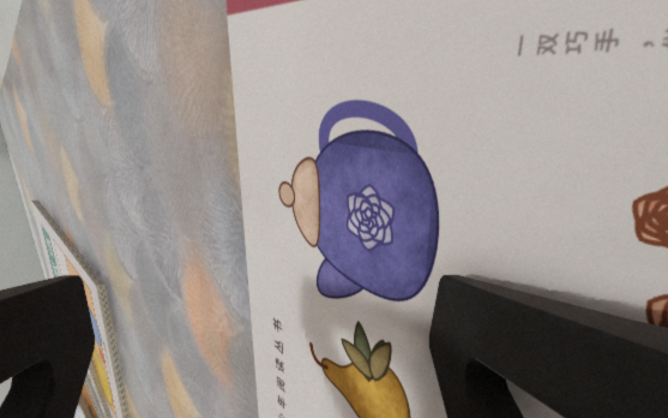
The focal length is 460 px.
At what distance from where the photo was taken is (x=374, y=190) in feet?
0.31

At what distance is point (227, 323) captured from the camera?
178 millimetres

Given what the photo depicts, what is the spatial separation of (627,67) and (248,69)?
7.9cm

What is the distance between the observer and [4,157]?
0.59 meters

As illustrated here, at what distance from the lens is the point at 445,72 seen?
0.08 meters

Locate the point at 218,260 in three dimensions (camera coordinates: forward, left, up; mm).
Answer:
(170, 45, -20)

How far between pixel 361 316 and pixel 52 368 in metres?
0.06

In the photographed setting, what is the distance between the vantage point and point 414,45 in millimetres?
81

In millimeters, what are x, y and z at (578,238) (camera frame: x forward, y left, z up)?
(68, -33, -5)

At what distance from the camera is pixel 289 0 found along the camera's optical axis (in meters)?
0.10

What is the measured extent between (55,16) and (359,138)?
0.830 feet

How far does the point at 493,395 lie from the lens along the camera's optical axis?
0.07 metres

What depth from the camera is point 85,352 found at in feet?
0.23

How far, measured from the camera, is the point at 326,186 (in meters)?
0.10

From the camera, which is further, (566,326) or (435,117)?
(435,117)

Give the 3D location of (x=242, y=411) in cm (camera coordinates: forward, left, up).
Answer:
(18.5, 4.0, -8.7)

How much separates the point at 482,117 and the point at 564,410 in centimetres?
4.4

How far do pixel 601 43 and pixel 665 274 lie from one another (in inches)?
1.15

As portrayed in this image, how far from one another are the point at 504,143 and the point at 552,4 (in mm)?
18
